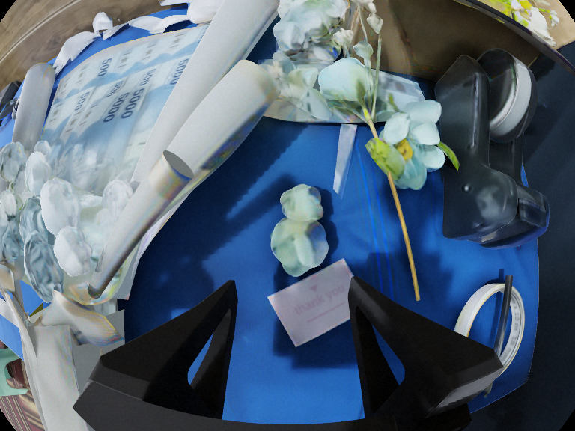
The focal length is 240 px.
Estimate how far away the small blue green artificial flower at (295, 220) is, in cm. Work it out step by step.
Actual size ≈ 5.3 cm
Edge pixels: (291, 188), (303, 273)
Apparent size = sqrt((303 - 291)^2 + (273 - 188)^2) = 86 px
Depth = focal length * actual size / apparent size = 240 * 5.3 / 86 = 14.8 cm
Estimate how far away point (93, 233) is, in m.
0.103
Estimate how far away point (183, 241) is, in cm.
16.1
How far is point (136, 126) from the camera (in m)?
0.156
